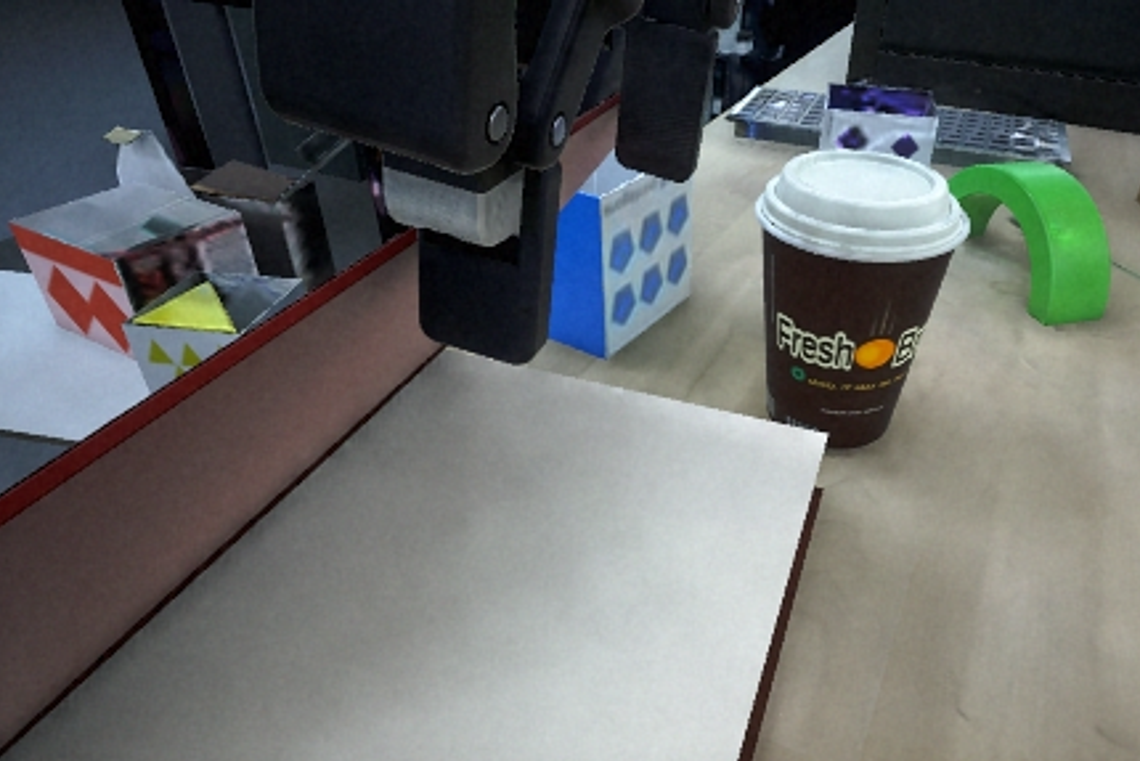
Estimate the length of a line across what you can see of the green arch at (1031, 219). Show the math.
Physical size ≈ 11.3 cm
Edge pixels: (988, 164), (1102, 309)
Size in the image = √((1102 - 988)² + (309 - 164)²) = 184 px
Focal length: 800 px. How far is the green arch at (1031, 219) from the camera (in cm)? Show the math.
Distance from the camera = focal length · physical size / size in the image = 800 · 11.3 / 184 = 49.1 cm
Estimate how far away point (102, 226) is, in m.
0.88
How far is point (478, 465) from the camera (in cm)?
30.7
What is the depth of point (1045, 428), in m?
0.40
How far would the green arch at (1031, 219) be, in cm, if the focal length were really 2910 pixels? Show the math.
Distance from the camera = focal length · physical size / size in the image = 2910 · 11.3 / 184 = 178.7 cm
